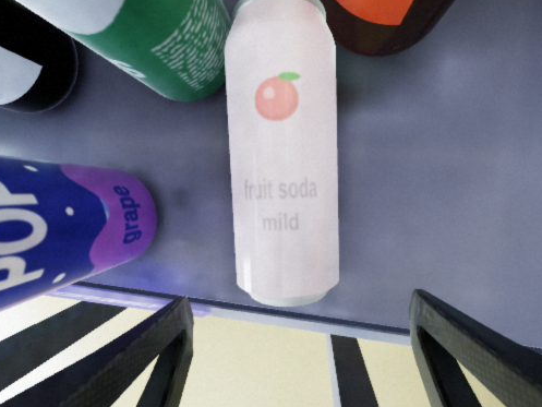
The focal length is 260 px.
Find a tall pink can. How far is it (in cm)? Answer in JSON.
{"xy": [276, 122], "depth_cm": 11.3}
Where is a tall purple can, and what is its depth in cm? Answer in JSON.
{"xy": [0, 236], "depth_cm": 8.6}
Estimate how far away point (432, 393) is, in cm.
8.0
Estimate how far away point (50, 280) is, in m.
0.110
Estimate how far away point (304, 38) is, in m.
0.111
